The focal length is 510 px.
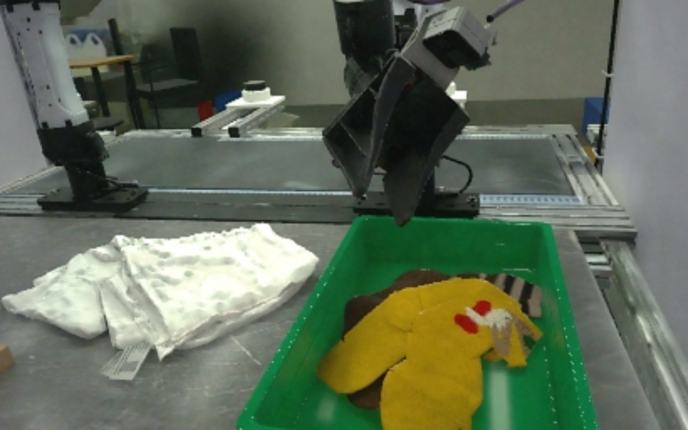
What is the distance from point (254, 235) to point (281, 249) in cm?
6.1

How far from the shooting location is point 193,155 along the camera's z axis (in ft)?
4.048

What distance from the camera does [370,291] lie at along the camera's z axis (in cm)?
61.9

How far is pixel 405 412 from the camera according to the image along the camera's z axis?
40.9 cm

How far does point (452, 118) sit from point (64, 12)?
1.482 m

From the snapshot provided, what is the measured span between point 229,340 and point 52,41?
61.0 cm

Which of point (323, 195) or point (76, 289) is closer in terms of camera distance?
point (76, 289)

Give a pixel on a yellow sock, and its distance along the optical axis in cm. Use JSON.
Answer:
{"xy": [440, 393], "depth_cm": 42.8}

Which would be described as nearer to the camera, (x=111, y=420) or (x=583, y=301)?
(x=111, y=420)

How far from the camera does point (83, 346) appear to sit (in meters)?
0.571

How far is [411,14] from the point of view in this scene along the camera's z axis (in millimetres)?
580

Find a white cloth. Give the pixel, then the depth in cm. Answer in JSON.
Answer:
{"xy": [170, 309], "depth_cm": 56.8}

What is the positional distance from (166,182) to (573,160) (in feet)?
2.702

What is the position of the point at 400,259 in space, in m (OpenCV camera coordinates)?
(0.075, 0.059, 0.677)

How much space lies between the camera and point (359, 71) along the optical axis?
513 millimetres

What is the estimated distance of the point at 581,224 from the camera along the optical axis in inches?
29.15

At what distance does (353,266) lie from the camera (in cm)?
62.2

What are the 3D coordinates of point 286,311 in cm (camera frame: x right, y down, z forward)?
(-6.7, 11.3, 59.9)

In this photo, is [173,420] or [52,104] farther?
[52,104]
